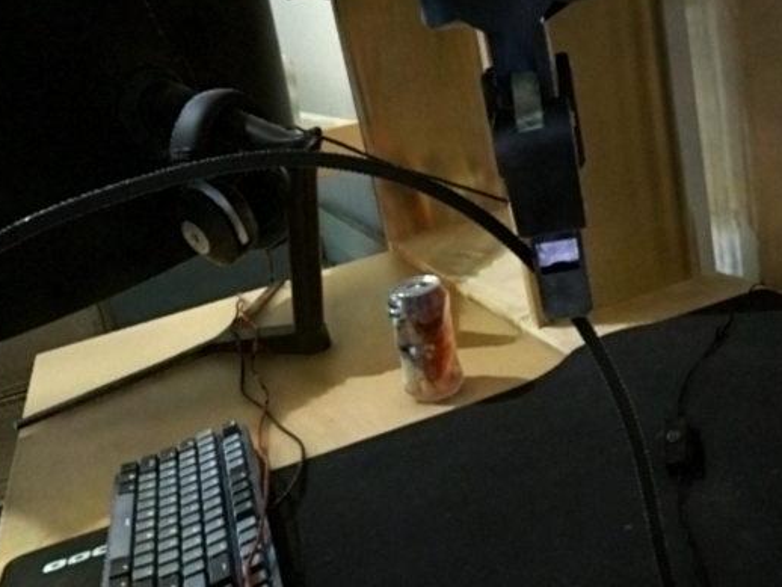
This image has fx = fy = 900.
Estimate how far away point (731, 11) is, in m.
0.983
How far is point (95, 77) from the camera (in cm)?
107.8
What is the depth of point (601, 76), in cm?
97.9
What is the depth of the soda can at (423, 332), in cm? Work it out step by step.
True size ~ 13.0 cm
Edges: (412, 277), (438, 399)
Size in pixels = sqrt((438 - 412)**2 + (399 - 277)**2) = 125 px
Distance = focal length * true size / size in pixels = 900 * 13.0 / 125 = 93.6 cm
